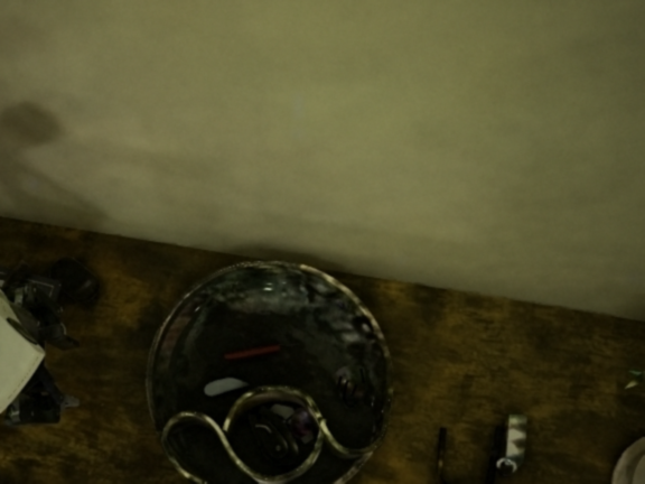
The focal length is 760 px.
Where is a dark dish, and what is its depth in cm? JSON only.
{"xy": [245, 316], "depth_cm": 92.3}
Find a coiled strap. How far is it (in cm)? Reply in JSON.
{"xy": [265, 438], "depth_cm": 85.0}
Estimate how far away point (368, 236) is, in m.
0.86
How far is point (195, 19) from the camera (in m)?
0.59
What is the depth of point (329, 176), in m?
0.76
